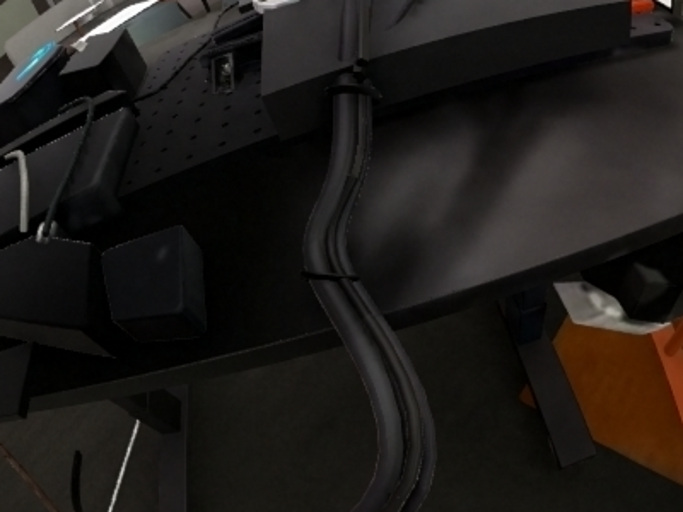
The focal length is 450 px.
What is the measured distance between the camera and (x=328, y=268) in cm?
18.4

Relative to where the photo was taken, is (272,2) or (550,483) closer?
(272,2)

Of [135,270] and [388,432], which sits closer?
[388,432]

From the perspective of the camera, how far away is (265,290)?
20.7 cm

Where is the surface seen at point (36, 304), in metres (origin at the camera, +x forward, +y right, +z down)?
(0.207, -0.168, 0.028)

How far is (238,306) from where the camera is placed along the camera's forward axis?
0.675ft

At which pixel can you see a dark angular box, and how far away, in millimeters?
(48, 306), 202 millimeters

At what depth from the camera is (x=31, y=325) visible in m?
0.20

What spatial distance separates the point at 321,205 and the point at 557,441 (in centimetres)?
72.3

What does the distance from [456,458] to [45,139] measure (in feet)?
2.77

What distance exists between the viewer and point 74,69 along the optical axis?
41.5 centimetres

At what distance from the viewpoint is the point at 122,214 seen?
28.5cm

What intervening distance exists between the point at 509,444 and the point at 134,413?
0.76 metres

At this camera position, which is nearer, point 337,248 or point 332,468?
point 337,248

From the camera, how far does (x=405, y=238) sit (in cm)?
20.2

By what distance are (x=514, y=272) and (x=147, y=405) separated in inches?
34.40

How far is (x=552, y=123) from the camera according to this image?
0.732ft

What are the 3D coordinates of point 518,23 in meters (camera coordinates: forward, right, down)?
(0.184, 0.084, -0.112)
